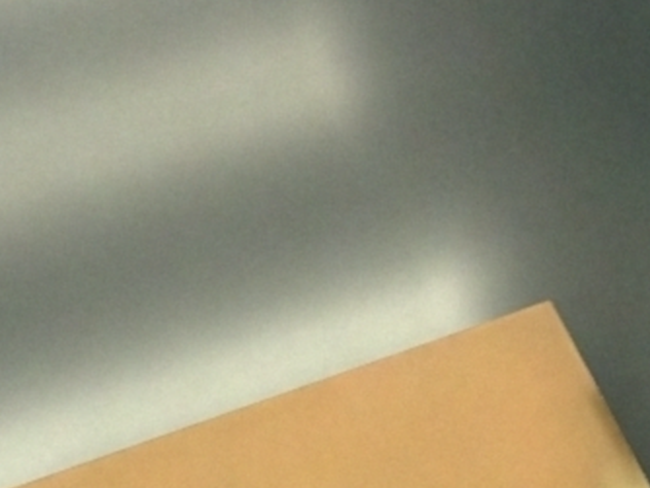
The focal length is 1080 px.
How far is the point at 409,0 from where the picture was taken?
0.451m

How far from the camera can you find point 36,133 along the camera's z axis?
420 mm

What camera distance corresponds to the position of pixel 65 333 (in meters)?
0.373

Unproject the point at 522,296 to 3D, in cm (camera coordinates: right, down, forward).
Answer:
(6.9, 1.8, 37.3)

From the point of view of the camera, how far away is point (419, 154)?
0.408 metres

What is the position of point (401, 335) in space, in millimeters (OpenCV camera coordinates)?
(26, 31, 366)

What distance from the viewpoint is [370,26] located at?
1.457 ft

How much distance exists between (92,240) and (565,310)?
16.8 cm

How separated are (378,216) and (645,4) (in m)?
0.153

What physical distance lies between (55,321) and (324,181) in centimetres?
10.7

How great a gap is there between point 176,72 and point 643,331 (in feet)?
0.671

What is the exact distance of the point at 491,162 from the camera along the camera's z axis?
1.328 ft

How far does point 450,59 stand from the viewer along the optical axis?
433 millimetres

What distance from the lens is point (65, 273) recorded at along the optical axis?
386 mm

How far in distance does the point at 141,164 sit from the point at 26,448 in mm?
115

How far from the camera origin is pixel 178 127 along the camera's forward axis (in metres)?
0.419

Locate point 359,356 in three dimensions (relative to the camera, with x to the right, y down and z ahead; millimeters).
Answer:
(12, 38, 363)
